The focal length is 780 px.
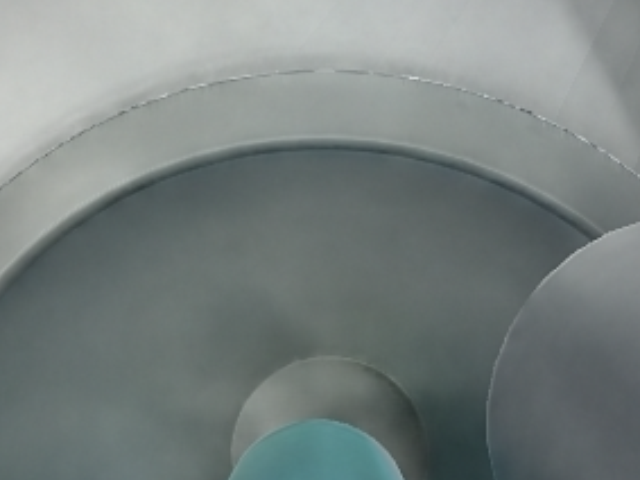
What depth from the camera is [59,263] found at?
13.7 cm

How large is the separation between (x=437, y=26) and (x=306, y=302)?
0.255 feet

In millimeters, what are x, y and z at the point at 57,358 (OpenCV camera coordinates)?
(-53, 24, 158)

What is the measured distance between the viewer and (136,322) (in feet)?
0.553

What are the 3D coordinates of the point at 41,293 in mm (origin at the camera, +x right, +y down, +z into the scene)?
(-50, 10, 141)

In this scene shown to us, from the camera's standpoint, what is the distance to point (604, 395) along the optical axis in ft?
0.082

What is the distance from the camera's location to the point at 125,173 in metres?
0.124

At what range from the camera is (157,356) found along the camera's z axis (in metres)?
0.177

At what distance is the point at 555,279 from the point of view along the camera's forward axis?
0.114 ft

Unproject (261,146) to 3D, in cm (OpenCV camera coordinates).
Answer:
(-0.9, -1.4, 12.4)

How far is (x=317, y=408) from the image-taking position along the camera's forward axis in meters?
0.190

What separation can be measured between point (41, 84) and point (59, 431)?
0.076 m

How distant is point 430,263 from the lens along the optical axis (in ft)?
0.551

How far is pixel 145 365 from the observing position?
177 millimetres
